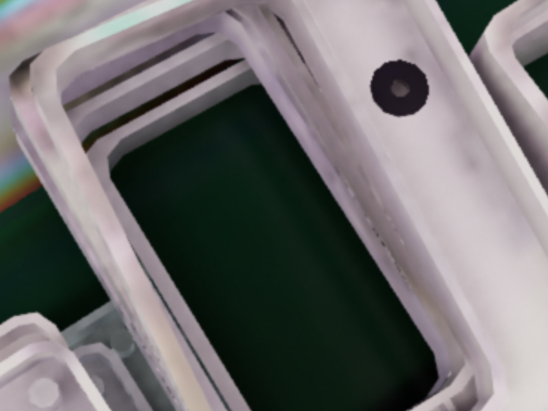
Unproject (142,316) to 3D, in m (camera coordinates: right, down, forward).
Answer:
(-0.019, 0.016, 0.198)

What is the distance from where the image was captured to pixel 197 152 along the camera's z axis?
10.20 inches

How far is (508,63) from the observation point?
0.210 metres

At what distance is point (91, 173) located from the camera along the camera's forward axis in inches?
7.90

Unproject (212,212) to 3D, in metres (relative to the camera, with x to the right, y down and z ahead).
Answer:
(-0.012, 0.001, 0.256)

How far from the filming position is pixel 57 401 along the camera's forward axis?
0.641 feet

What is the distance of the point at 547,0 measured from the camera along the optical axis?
21.8 centimetres

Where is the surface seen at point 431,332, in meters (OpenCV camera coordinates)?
(0.027, 0.022, 0.226)

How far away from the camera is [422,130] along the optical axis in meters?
0.217

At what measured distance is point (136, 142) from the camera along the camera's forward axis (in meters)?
0.255

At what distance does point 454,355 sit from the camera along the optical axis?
21.5 cm

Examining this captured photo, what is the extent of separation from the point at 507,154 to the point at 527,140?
0.010 metres

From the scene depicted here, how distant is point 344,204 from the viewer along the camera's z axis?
9.16 inches

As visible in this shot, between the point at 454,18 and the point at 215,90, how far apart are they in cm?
5.4
